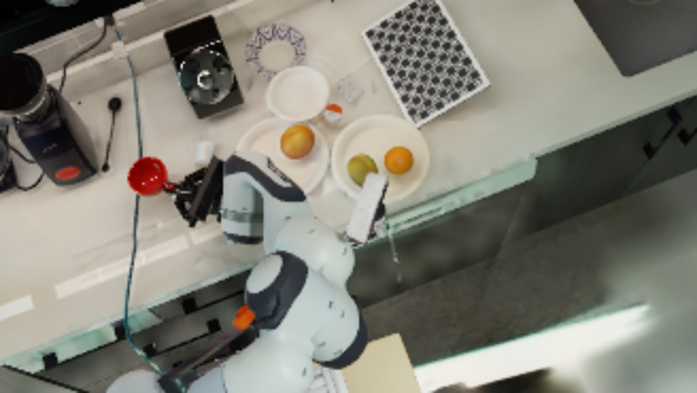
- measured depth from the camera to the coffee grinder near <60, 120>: 1.60 metres
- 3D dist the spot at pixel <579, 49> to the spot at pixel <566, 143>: 0.24 metres
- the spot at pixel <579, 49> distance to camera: 1.80 metres
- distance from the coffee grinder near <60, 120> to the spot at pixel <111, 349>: 0.62 metres
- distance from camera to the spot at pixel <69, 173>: 1.69 metres
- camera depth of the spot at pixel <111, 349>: 1.85 metres
